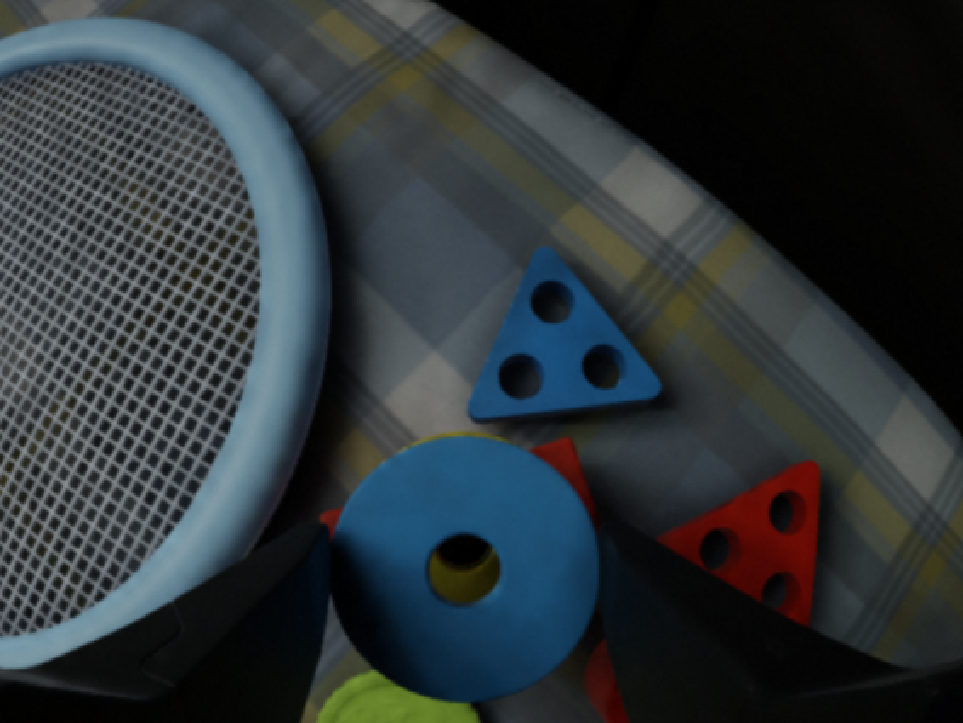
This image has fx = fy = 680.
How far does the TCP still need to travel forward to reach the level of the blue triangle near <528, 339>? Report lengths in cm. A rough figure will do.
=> 8 cm.
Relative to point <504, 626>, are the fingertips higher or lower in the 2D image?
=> Higher.
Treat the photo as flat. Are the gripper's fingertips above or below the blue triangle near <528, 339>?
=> Below.
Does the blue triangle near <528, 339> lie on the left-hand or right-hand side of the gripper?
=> Right.
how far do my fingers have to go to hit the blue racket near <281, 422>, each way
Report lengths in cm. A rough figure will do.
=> Left 4 cm / up 0 cm / forward 6 cm.
